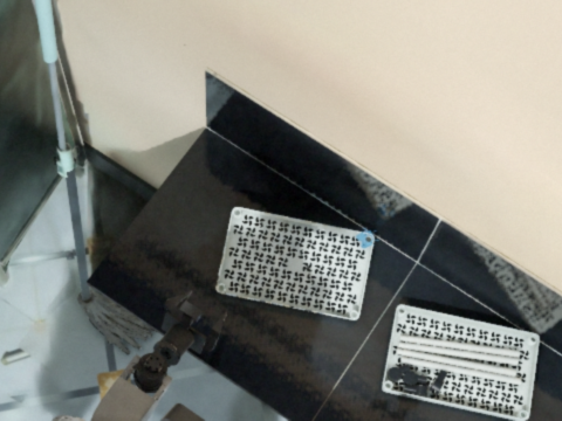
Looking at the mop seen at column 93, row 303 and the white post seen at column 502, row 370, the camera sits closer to the white post.
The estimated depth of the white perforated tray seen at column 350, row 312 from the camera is 2.56 metres.
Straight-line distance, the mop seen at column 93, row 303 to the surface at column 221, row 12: 1.36 metres.
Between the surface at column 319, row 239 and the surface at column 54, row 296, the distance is 1.14 metres.
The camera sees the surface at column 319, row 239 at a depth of 2.61 metres.
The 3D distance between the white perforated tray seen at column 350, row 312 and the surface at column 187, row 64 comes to 0.66 metres.
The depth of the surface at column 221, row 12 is 2.20 metres.
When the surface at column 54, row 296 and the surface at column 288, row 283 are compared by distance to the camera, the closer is the surface at column 288, row 283.
